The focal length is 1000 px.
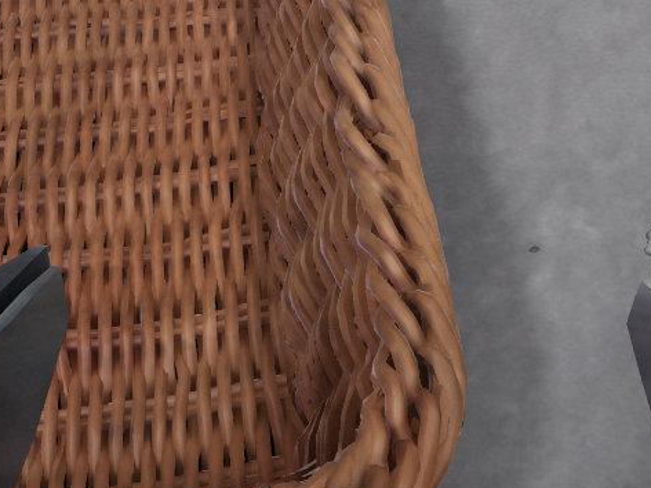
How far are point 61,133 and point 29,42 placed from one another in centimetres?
3.8

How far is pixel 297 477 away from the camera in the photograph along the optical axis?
0.666 feet

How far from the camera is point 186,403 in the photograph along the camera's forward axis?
0.232 metres

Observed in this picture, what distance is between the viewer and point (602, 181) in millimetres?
271

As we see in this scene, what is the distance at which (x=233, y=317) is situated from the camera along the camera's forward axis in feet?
0.793

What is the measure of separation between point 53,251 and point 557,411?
0.131m

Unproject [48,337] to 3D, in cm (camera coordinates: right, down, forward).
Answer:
(-3.5, 1.2, 12.7)

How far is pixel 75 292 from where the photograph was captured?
0.252 meters

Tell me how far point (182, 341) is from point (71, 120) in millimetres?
81

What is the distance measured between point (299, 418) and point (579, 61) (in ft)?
0.473

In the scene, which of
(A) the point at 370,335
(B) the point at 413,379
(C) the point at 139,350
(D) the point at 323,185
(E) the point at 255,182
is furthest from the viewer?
(E) the point at 255,182

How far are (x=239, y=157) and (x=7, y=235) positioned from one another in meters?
0.064

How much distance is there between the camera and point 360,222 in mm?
197

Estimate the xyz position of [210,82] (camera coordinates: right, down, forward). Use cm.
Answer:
(-3.4, -4.7, 29.2)

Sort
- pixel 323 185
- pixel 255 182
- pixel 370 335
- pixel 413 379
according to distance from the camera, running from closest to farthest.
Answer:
pixel 413 379 < pixel 370 335 < pixel 323 185 < pixel 255 182

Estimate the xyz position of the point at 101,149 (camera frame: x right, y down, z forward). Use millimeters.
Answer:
(-62, -26, 279)

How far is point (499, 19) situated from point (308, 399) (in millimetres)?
150

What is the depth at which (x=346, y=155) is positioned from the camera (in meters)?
0.206

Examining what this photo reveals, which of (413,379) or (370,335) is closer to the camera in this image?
(413,379)

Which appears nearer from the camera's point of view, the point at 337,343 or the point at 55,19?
the point at 337,343

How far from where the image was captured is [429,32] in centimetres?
31.2

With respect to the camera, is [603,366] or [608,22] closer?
[603,366]

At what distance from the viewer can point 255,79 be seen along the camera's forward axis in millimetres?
292
